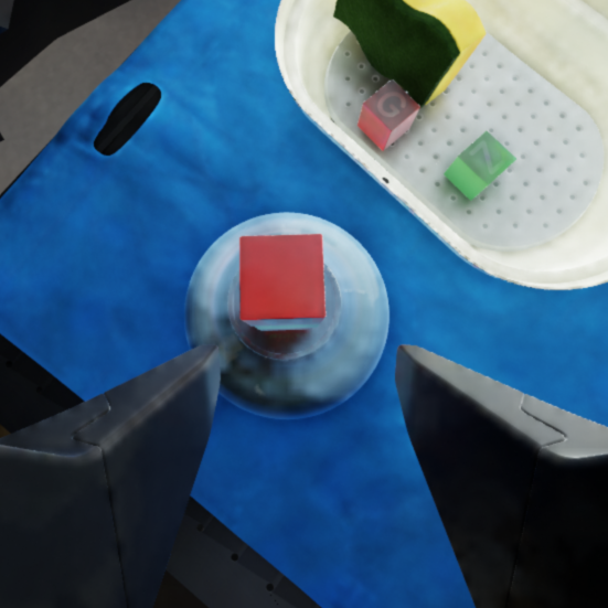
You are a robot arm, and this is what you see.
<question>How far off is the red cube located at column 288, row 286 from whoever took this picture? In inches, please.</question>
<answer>5.5 in</answer>
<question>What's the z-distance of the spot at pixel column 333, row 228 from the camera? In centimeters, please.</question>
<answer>26.0 cm</answer>
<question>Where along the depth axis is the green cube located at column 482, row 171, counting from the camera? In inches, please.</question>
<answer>11.1 in</answer>
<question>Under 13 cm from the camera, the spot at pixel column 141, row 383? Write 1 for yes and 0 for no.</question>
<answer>1</answer>
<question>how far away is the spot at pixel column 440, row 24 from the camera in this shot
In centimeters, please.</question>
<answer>24.8 cm</answer>
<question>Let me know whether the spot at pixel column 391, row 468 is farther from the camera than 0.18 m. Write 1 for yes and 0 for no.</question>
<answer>1</answer>
